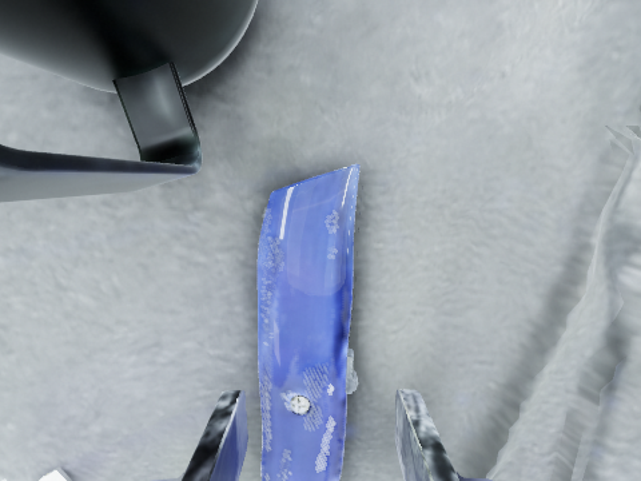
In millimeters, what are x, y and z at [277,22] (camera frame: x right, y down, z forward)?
(-14, -69, 101)

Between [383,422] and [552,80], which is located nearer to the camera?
[552,80]

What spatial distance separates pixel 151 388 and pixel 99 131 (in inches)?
3.76

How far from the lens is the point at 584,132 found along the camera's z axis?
0.11 metres

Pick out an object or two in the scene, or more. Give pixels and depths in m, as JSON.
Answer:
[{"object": "blue box cutter", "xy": [315, 309], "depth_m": 0.106}]

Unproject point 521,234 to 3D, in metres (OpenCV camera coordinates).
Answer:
(0.074, -0.002, 0.118)

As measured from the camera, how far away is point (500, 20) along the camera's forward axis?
0.10 meters

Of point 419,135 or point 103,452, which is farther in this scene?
point 103,452

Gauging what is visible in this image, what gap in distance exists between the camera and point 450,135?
0.364 feet

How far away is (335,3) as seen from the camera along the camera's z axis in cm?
10.1

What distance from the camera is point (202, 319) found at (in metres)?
0.12

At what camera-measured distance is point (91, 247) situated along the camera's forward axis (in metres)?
0.11

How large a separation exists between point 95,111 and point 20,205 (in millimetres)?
43

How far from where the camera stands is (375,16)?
0.332ft

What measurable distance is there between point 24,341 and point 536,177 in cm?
19.9

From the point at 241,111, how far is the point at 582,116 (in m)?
0.12

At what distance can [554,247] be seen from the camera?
0.12 meters
